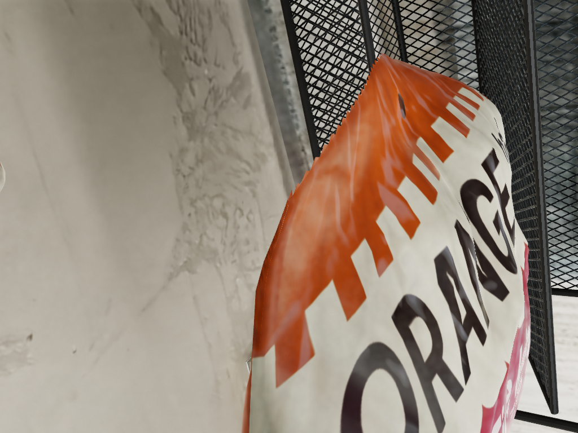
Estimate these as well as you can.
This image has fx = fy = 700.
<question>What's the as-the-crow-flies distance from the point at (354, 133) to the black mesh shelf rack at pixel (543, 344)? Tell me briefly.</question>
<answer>Roughly 27.6 cm.</answer>
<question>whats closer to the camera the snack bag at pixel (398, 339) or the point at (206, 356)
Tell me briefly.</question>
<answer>The snack bag at pixel (398, 339), I think.</answer>
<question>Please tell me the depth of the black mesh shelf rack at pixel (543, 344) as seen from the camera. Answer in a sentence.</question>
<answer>The black mesh shelf rack at pixel (543, 344) sits about 32.2 cm away.</answer>
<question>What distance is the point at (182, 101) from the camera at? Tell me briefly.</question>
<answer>Roughly 37.2 cm.</answer>
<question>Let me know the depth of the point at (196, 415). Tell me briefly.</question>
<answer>Looks like 38.4 cm.</answer>
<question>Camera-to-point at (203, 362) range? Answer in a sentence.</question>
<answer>Its depth is about 38.9 cm.</answer>
